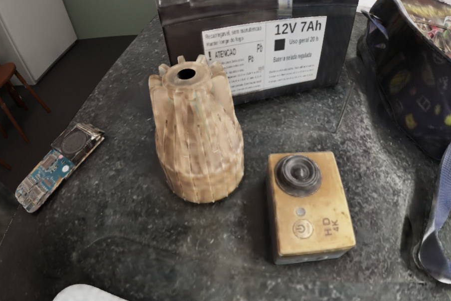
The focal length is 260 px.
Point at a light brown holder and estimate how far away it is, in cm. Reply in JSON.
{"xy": [184, 142], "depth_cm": 12.4}
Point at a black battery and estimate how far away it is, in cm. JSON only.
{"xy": [278, 55], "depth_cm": 18.3}
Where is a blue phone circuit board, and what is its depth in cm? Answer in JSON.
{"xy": [30, 196], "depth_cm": 17.4}
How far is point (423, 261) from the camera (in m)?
0.107
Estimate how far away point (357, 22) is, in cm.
30.6
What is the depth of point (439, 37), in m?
0.199
